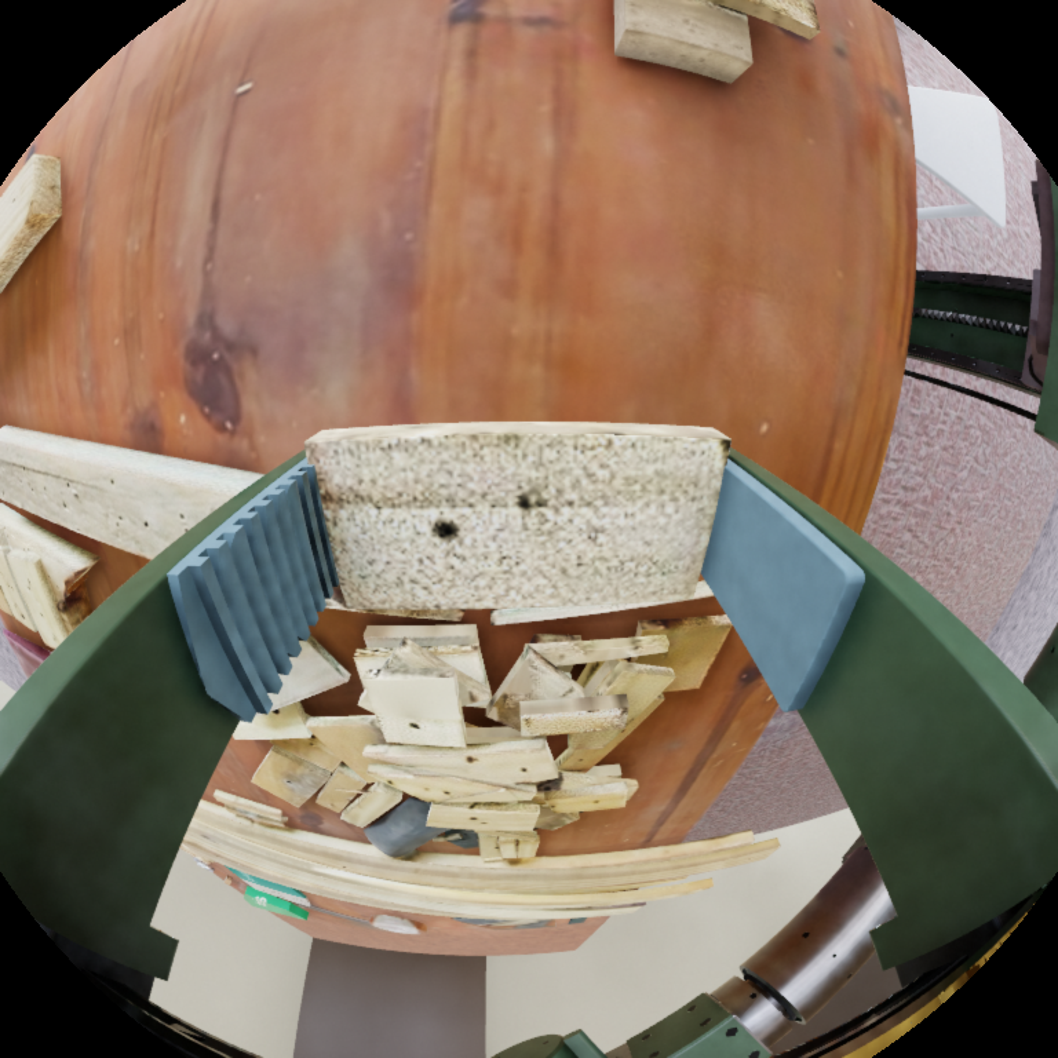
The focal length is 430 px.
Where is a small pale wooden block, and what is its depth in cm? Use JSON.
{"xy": [386, 515], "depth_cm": 7.2}
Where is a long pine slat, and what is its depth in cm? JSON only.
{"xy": [637, 872], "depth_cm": 32.4}
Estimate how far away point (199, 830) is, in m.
0.29
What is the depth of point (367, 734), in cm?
21.4
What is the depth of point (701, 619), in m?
0.20
